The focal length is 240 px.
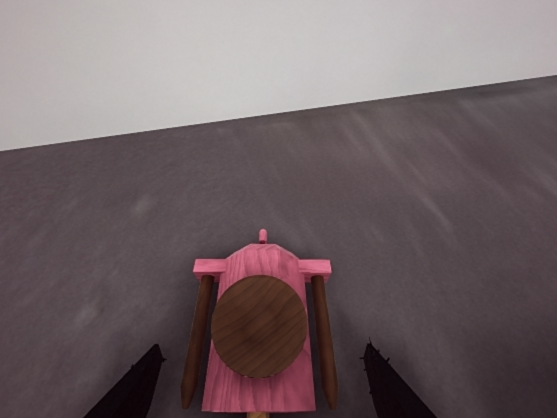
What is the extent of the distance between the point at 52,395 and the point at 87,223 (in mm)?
114

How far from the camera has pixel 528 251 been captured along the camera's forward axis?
0.186 m

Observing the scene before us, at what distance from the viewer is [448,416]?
4.87 inches

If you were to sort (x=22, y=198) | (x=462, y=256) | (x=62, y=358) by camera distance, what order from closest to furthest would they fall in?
1. (x=62, y=358)
2. (x=462, y=256)
3. (x=22, y=198)

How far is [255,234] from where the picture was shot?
187 mm

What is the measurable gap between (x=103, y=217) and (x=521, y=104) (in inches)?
19.55

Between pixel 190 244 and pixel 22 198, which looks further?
pixel 22 198

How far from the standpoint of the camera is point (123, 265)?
0.167 m

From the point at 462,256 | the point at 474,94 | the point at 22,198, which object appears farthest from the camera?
the point at 474,94

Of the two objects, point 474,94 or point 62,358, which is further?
point 474,94

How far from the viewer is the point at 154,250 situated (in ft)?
0.575

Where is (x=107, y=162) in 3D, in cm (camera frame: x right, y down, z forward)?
(-17.0, -4.6, 23.4)

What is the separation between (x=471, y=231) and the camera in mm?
196

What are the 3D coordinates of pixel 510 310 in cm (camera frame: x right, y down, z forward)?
(14.6, 6.4, 15.8)

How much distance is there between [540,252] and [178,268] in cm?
26.5

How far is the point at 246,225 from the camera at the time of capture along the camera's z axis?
19.2 cm

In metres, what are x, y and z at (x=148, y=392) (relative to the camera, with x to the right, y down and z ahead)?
(-0.050, 0.071, 0.091)

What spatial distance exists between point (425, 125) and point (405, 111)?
33mm

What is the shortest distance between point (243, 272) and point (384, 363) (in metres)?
0.067

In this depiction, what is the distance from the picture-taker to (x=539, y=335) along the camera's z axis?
0.149 meters

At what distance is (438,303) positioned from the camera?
0.522 feet

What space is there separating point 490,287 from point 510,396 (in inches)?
2.44

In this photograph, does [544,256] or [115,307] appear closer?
[115,307]
